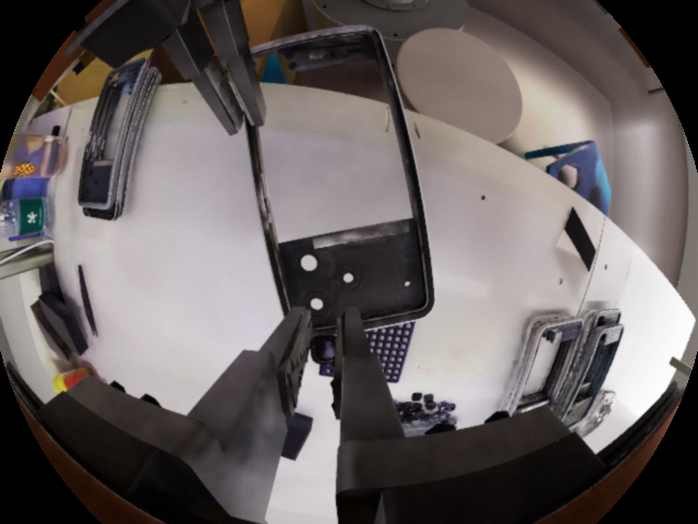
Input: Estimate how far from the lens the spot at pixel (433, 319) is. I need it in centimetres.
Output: The spot at pixel (433, 319) sits 21.6cm from the camera.
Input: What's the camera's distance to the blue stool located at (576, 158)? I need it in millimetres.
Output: The camera is separated from the blue stool located at (576, 158) by 479mm.
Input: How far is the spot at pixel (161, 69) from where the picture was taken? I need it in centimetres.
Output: The camera is separated from the spot at pixel (161, 69) by 21.2cm.
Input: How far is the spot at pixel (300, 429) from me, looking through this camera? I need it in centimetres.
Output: The spot at pixel (300, 429) appears at a camera distance of 21.9cm.
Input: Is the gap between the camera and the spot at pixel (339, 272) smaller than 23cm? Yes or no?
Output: yes
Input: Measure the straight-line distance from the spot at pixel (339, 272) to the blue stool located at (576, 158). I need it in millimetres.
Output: Straight-line distance, the spot at pixel (339, 272) to the blue stool located at (576, 158): 842mm.
